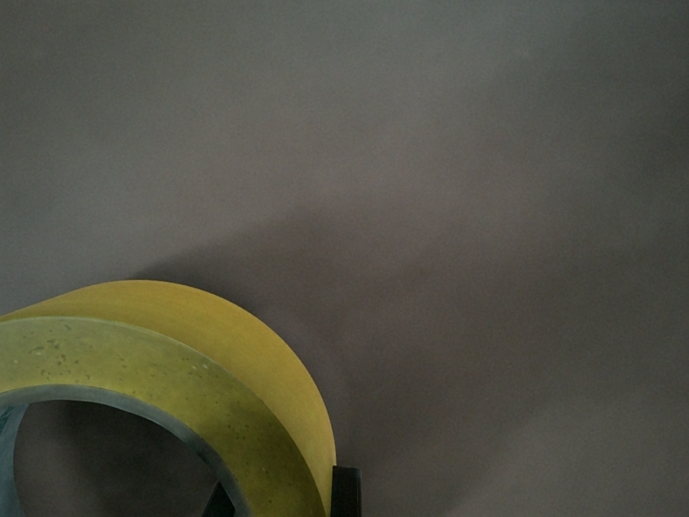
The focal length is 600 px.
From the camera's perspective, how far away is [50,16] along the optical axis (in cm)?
18.3

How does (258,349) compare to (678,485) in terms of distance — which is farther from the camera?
(678,485)

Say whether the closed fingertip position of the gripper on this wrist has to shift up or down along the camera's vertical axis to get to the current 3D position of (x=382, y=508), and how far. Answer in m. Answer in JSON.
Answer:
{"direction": "down", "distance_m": 0.019}

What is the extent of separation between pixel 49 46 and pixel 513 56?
143 millimetres

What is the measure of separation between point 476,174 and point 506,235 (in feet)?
0.071

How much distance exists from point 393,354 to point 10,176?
0.439 ft

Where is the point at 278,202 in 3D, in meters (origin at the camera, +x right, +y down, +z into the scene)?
(-0.021, -0.018, 0.188)

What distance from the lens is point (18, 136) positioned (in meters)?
0.187

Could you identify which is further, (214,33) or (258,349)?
(214,33)

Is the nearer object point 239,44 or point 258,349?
point 258,349

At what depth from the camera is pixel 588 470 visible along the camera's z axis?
0.647ft

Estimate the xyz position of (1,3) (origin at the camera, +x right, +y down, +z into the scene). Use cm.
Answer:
(-10.5, -7.8, 18.2)

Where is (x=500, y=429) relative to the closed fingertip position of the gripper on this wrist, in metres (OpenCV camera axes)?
(0.064, -0.008, 0.041)

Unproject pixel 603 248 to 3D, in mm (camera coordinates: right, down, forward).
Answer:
(82, -3, 189)

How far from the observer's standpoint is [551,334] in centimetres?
19.2

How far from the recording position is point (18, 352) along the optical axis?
120 millimetres

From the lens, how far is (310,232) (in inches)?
7.45

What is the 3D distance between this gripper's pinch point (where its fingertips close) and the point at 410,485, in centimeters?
5.7

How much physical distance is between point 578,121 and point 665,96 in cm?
2.7

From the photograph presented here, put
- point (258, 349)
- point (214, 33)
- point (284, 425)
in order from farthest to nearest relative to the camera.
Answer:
point (214, 33), point (258, 349), point (284, 425)

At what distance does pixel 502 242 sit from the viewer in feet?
0.620

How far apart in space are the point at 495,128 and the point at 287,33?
0.231 ft

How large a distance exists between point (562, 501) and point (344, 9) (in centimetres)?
17.3

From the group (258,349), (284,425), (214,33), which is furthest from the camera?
(214,33)

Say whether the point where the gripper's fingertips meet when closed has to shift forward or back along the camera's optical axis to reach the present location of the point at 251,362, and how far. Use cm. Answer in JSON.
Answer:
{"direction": "back", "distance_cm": 2.1}

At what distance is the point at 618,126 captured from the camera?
7.28 inches

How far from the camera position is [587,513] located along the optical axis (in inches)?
7.82
